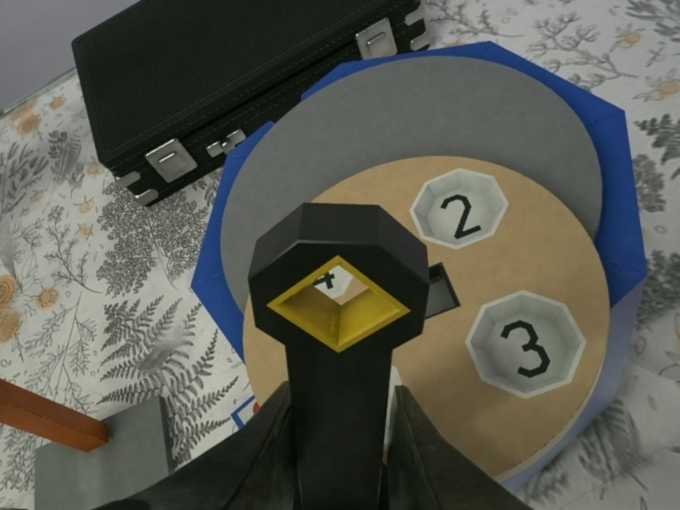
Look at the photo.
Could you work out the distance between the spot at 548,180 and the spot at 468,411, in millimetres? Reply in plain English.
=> Approximately 98 millimetres.
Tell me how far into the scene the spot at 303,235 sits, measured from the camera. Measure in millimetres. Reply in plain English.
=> I'd say 91 millimetres.
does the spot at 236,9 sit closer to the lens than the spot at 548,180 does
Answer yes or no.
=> no
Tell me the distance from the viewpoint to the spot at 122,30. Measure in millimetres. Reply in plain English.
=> Roughly 562 millimetres from the viewpoint.
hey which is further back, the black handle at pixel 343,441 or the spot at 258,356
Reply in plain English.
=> The spot at 258,356 is farther.
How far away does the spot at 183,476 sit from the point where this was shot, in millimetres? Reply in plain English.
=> The depth is 84 millimetres.
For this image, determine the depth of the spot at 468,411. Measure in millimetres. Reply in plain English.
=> 180 millimetres, roughly.
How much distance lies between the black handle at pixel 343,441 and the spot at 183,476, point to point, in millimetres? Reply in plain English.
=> That's roughly 53 millimetres.
